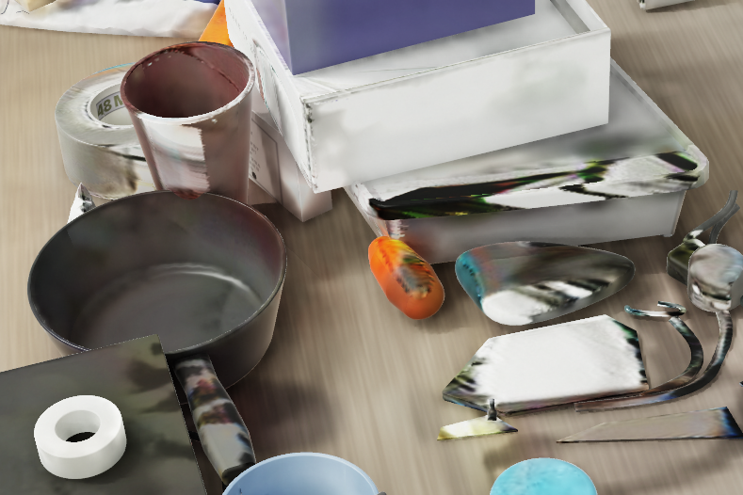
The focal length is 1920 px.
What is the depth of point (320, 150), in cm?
127.1
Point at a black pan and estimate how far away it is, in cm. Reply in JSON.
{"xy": [128, 245], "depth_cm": 134.2}
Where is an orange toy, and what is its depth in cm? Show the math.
Pixel: (388, 255)
Endpoints: (382, 289), (428, 263)
Size in pixels = √((428 − 382)² + (289 − 263)²) = 53 px
Physical size ≈ 3.5 cm
Depth = focal length × physical size ÷ size in pixels = 1920 × 3.5 ÷ 53 = 126.8 cm
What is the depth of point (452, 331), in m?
1.28
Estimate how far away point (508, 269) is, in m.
1.28
